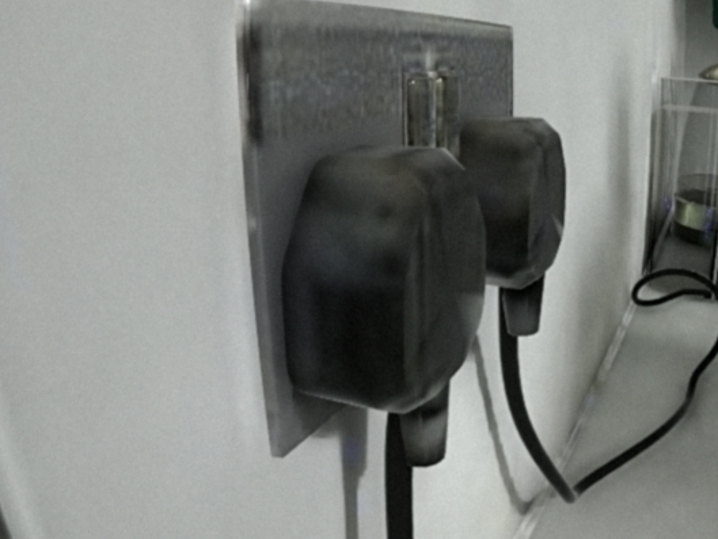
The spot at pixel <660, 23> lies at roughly 68.5 cm from the camera.
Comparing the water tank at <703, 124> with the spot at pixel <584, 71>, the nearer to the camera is the spot at pixel <584, 71>.
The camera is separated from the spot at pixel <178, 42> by 9.8 cm.
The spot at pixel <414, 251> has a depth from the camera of 12.0 cm.
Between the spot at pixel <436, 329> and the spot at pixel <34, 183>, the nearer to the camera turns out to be the spot at pixel <34, 183>.
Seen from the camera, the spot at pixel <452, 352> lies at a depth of 14.3 cm.
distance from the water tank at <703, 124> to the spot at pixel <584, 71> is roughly 34.0 cm
